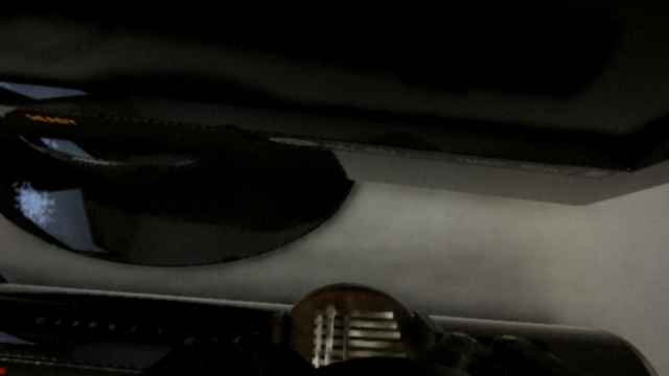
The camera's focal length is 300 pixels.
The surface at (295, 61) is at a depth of 0.133 metres.
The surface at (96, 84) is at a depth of 0.178 metres.
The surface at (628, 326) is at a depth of 0.254 metres.
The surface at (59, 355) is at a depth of 0.193 metres.
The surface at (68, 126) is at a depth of 0.221 metres.
